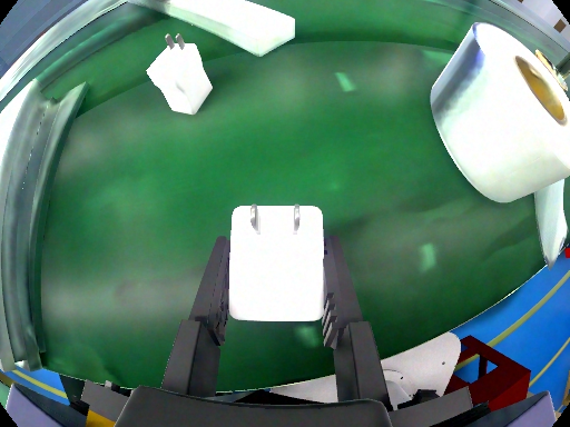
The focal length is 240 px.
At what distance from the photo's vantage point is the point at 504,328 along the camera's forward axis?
2.639 ft

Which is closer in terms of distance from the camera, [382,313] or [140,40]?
[382,313]

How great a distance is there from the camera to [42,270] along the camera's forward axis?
0.581 ft

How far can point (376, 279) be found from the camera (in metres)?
0.173

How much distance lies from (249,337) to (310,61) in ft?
0.920

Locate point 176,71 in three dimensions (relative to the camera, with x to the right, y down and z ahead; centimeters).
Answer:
(-9.0, -11.7, 15.6)

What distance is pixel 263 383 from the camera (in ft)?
0.509

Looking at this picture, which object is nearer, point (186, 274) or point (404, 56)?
point (186, 274)

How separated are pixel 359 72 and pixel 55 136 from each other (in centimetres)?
41.3

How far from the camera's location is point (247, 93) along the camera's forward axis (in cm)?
21.6

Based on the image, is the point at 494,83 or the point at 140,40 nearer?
the point at 494,83

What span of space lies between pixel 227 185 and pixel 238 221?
11.9 centimetres

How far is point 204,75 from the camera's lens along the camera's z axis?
0.635 feet

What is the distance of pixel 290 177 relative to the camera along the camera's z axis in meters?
0.194

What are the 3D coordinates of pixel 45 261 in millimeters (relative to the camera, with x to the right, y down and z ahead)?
(-299, 60, 180)

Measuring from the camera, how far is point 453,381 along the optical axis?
55.5 centimetres

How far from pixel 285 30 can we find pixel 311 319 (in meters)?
0.285

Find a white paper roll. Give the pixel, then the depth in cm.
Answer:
(501, 110), 11.5 cm
